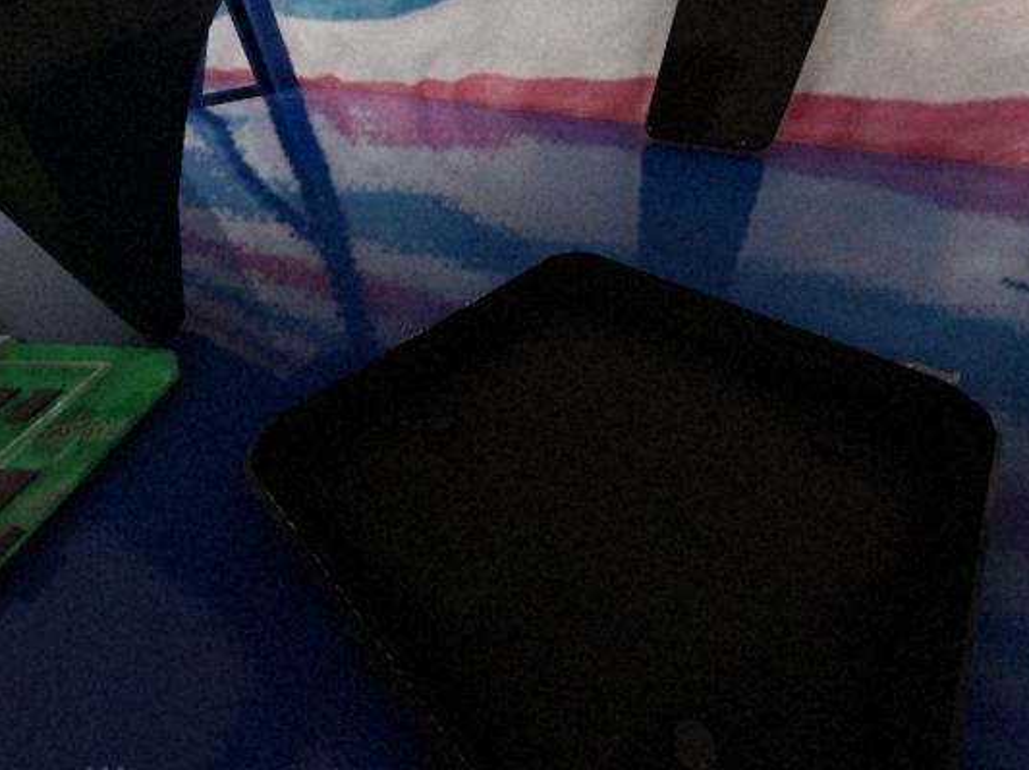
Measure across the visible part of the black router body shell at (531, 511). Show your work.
Physical span ≈ 12.8 cm
Endpoints: (268, 511), (992, 511)
Span in the image = 992 - 268 = 724 px
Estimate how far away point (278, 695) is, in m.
0.066
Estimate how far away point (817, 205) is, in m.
0.194
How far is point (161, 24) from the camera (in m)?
0.108
